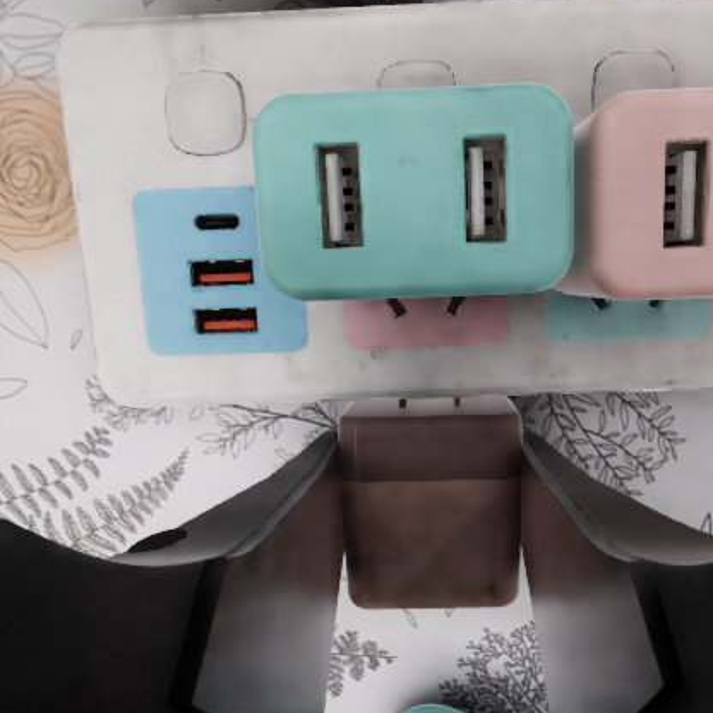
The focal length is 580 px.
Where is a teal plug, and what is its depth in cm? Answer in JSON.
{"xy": [436, 165], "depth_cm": 7.0}
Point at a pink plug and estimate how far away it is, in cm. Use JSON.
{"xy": [403, 472], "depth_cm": 12.6}
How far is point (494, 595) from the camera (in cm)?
13.0
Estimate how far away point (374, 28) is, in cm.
11.1
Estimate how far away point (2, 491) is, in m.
0.160
